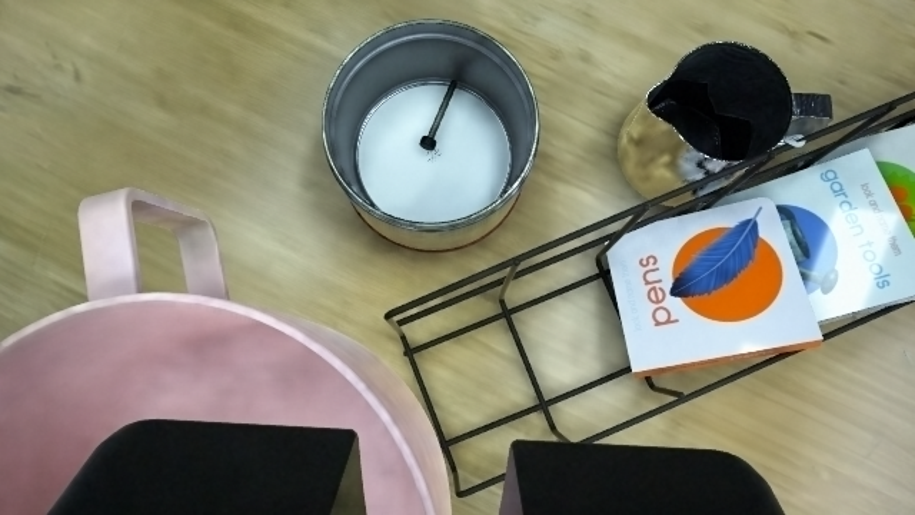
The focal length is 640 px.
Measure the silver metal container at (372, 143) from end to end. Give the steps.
True span ≈ 12.4 cm
Edge pixels: (377, 234), (479, 30)
Apparent span = √((479 − 377)² + (234 − 30)²) = 228 px
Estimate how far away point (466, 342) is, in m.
0.399
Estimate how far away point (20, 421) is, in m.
0.167
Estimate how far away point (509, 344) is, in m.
0.400
